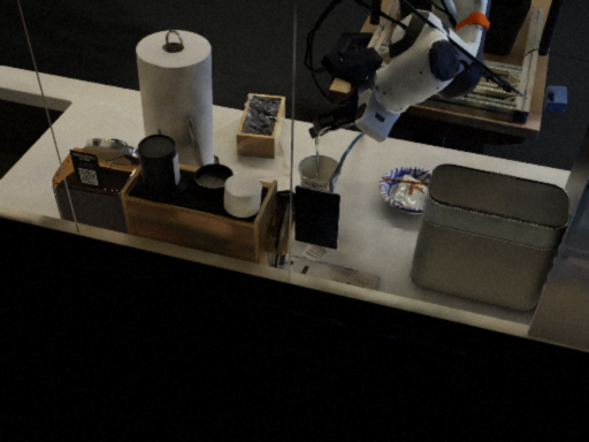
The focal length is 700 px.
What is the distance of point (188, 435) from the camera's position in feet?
5.084

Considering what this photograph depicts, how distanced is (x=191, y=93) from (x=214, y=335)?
0.466 meters

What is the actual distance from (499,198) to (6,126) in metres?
1.362

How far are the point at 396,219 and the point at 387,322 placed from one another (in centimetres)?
34.1

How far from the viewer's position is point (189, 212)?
121.4cm

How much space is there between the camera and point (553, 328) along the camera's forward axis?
1.113m

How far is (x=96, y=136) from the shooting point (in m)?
1.677

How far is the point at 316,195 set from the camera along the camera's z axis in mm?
1069

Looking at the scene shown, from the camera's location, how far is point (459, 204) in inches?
47.34

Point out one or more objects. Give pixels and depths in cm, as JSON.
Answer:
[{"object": "wooden organizer", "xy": [208, 216], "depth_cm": 120.8}, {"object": "grey bin", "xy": [459, 244], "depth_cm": 124.9}, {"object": "black cylinder", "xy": [170, 178], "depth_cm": 121.9}]

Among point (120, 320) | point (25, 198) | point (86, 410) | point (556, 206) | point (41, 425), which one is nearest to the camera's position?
point (556, 206)

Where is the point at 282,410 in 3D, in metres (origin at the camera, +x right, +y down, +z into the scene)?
(-0.024, 0.370, 1.372)

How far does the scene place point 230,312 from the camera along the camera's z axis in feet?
3.974

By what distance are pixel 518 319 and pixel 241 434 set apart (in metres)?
0.619

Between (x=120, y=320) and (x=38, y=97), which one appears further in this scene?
(x=38, y=97)

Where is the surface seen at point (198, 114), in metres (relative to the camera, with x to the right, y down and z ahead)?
(-0.192, -0.213, 1.402)

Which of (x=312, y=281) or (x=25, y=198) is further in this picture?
(x=25, y=198)

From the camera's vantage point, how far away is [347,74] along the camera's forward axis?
126.9cm
